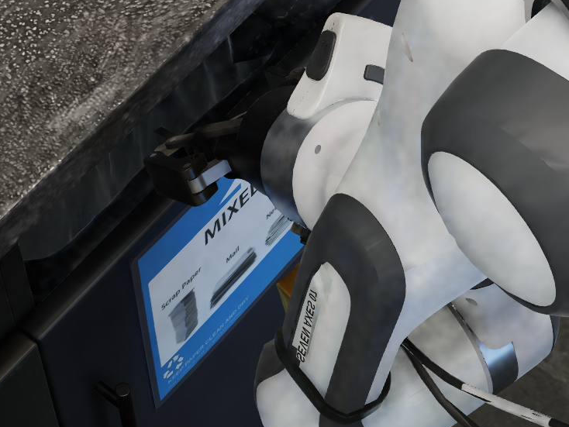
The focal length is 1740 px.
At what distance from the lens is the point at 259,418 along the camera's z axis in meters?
1.673

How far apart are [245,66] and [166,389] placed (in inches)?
11.17

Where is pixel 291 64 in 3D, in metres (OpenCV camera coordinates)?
(0.006, -0.113, 1.322)

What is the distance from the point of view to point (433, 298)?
81.7 cm

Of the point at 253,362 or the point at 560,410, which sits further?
the point at 560,410

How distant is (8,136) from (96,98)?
0.060m

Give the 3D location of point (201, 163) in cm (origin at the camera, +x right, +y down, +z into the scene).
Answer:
(-5.3, -3.2, 110.4)

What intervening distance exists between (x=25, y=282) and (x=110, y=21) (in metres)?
0.192

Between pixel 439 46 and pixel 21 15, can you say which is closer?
pixel 439 46

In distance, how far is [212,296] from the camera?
140.1cm

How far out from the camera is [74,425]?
52.03 inches

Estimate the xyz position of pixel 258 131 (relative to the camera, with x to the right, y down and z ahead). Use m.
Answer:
(-0.016, -0.050, 1.065)

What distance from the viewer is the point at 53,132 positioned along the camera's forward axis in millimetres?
1069

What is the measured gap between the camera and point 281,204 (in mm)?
1033

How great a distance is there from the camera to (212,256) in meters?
1.358

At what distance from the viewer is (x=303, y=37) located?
133.7 cm

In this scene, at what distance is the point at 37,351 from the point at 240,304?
296 millimetres

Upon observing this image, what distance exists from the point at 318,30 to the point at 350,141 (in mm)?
395

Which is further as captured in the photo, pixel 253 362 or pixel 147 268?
pixel 253 362

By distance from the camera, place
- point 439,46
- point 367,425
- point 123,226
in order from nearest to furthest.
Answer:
point 439,46, point 367,425, point 123,226

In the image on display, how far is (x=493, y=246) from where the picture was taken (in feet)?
1.945

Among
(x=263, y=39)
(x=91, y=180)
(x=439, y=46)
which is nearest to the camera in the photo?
(x=439, y=46)
